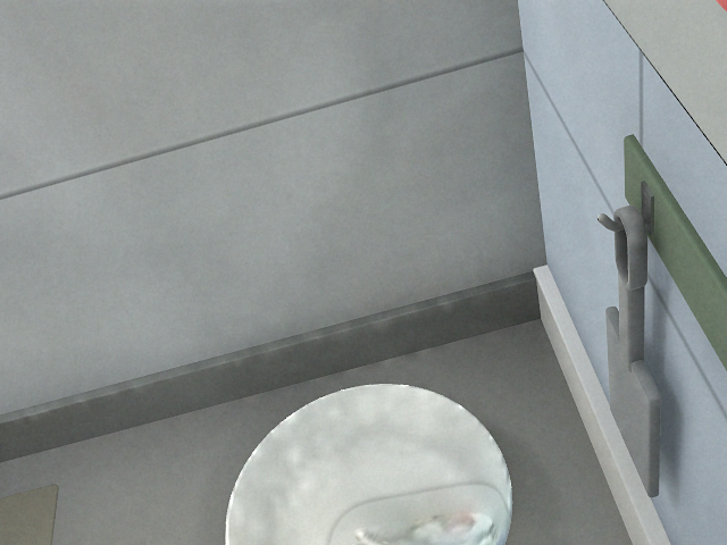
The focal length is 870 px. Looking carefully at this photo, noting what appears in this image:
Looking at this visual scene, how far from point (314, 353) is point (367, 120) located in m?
0.215

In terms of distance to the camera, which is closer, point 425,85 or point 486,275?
point 425,85

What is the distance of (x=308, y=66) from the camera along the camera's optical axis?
20.88 inches

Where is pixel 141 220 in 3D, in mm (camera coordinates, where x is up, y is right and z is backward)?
(35, -151, -593)

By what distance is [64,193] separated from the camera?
1.863ft

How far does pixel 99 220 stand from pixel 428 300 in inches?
10.08

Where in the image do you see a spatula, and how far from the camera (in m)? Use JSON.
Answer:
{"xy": [640, 392], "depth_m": 0.409}

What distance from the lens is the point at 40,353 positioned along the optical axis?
2.184ft

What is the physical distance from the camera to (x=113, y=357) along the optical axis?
0.680 m

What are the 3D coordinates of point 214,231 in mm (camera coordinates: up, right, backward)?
(29, -104, -608)

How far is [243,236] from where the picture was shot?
0.616 m

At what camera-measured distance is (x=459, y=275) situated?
0.675 m

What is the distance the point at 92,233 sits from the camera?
59.4 centimetres

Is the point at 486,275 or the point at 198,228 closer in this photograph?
the point at 198,228

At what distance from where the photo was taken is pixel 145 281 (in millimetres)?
631

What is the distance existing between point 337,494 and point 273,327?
0.457ft

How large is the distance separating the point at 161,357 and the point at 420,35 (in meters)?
0.328

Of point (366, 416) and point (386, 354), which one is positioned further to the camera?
point (386, 354)
